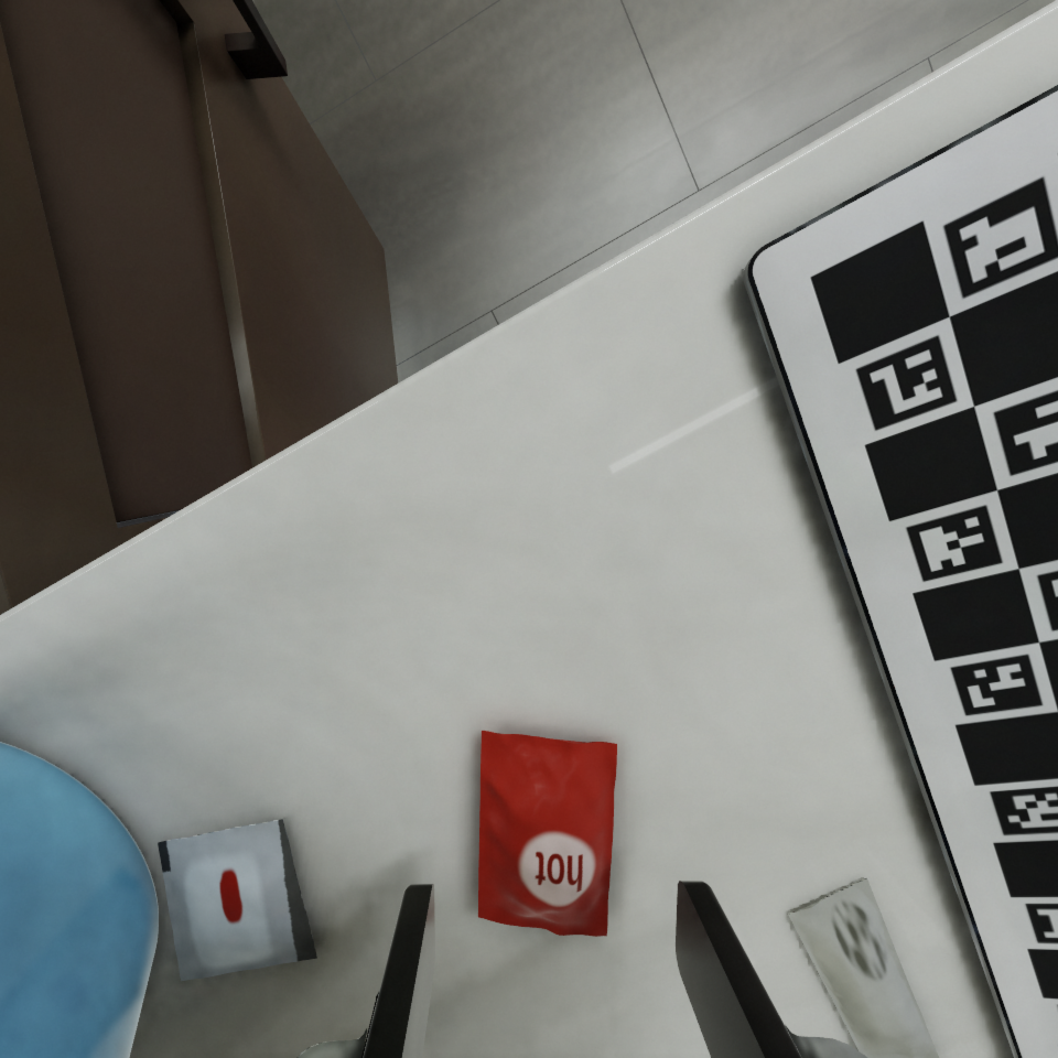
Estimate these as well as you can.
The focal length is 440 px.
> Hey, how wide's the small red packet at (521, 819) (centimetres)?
3.9 centimetres.
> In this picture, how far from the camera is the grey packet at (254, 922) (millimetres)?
134 millimetres.
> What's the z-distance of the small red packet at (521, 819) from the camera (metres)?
0.119 metres.
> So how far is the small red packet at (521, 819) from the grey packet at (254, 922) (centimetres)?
9.2 centimetres.
